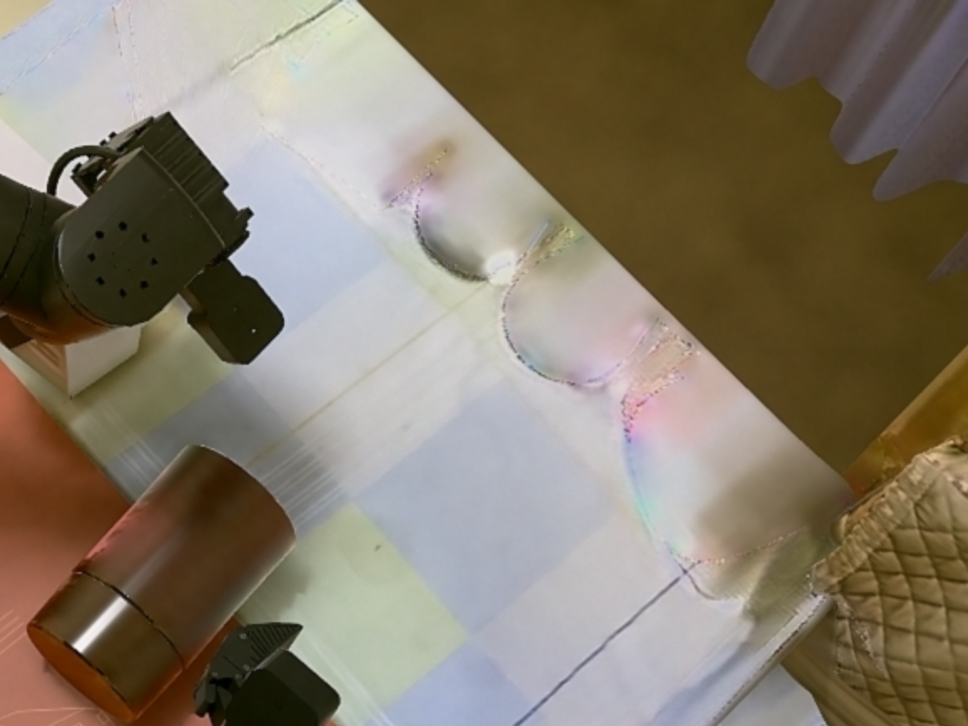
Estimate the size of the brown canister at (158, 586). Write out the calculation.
True span ≈ 19.8 cm
Endpoints: (70, 683), (257, 480)
Span in the image = √((257 − 70)² + (683 − 480)²) = 276 px
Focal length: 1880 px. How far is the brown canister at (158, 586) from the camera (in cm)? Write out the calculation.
Distance = focal length × true span ÷ span in the image = 1880 × 19.8 ÷ 276 = 134.9 cm
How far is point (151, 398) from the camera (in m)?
1.47
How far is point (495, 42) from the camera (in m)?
2.48
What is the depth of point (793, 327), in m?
2.38
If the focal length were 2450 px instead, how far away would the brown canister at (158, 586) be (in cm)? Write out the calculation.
Distance = focal length × true span ÷ span in the image = 2450 × 19.8 ÷ 276 = 175.8 cm
